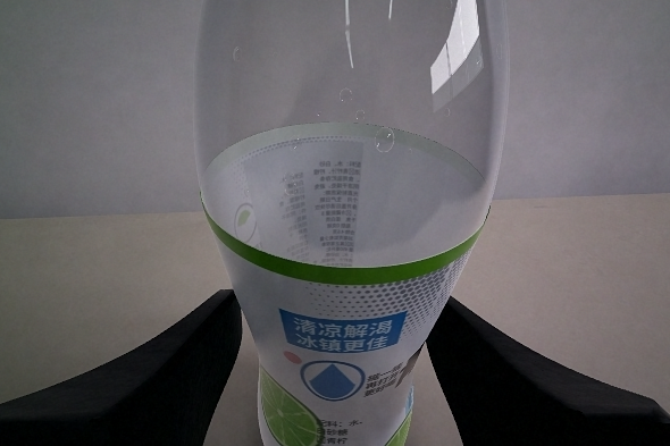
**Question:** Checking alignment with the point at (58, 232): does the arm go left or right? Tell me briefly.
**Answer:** Going by the photo, left.

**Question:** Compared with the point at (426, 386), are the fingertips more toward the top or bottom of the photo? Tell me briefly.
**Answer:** The fingertips are closer to the top edge than the point at (426, 386).

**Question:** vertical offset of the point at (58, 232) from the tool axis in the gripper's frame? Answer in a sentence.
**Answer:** Move the gripper 2.4 centimeters down.

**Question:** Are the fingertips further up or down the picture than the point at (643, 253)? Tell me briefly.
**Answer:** The fingertips are further down in the picture.

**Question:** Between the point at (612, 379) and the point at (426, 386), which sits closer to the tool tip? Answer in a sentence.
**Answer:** I'd say the point at (426, 386).

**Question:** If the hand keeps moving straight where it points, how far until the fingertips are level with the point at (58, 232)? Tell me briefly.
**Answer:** About 15.3 centimeters, forward only.

